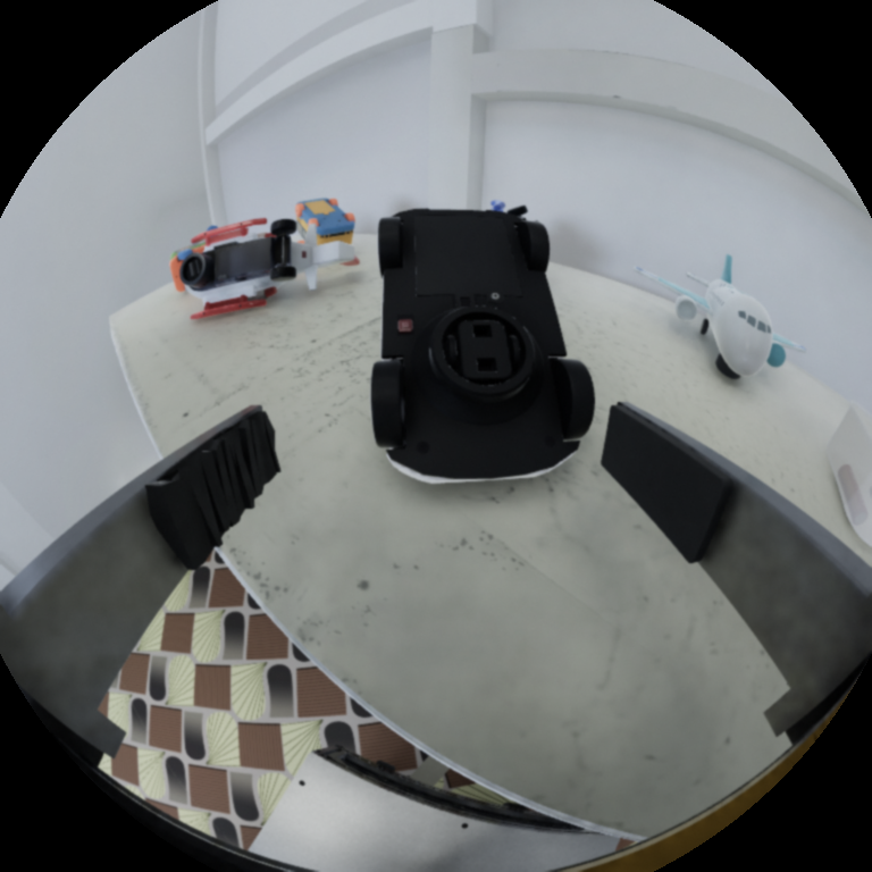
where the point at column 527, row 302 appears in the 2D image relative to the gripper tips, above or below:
above
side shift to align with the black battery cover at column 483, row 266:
right: 2.0 cm
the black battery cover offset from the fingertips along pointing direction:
6.7 cm
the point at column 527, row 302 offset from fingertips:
right: 3.7 cm, up: 3.8 cm, forward: 5.6 cm
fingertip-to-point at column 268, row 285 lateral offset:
left: 16.5 cm
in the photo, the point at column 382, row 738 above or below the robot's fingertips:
below
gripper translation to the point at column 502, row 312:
right: 2.3 cm, up: 3.3 cm, forward: 3.9 cm
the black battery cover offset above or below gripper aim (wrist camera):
up: 5.4 cm
